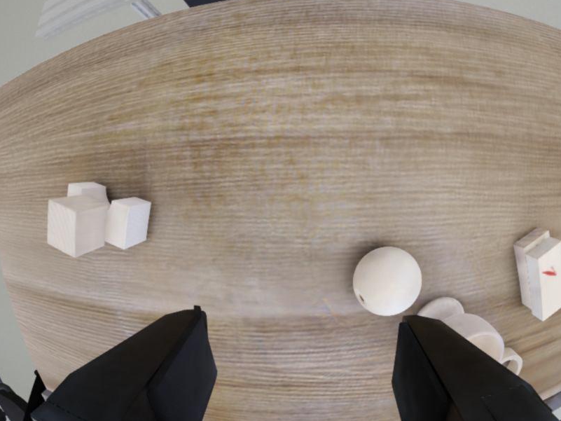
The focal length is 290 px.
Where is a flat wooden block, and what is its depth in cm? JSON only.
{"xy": [550, 286], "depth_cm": 15.4}
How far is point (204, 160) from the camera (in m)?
0.181
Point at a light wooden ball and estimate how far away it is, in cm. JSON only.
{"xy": [393, 283], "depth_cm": 14.4}
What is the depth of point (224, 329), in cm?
19.0
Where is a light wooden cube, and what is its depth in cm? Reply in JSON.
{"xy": [68, 214], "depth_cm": 12.1}
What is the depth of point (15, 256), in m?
0.191
